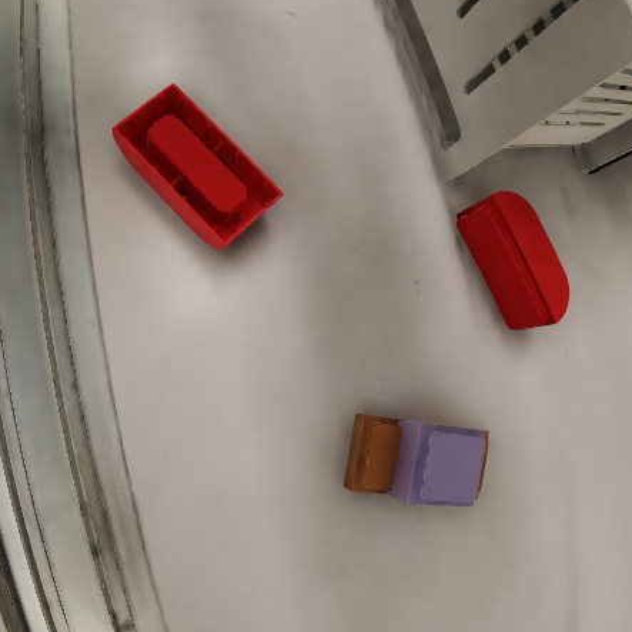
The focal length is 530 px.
Let me know the depth of the red rounded toy brick at pixel column 497, row 247. [centimetres]
22.6 centimetres
depth from camera for the red rectangular toy brick at pixel column 160, row 146
[centimetres]
18.6 centimetres
Range to the spot at column 200, row 211 in centimetres?
20.4 centimetres
How far back from the lens is the spot at column 102, row 190 in centimetres?
19.9 centimetres
Tell me if the spot at column 37, row 488 is farther away than the spot at column 266, row 117. (Y/N)
N
What is the distance between the camera and the spot at column 96, row 321 in centimetres?
20.9 centimetres
